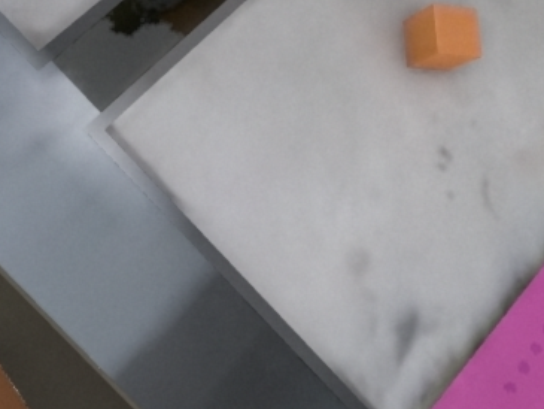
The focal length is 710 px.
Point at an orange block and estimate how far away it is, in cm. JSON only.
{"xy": [429, 44], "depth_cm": 38.8}
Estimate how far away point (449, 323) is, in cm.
38.4
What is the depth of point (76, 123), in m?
0.34
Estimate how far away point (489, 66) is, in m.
0.43
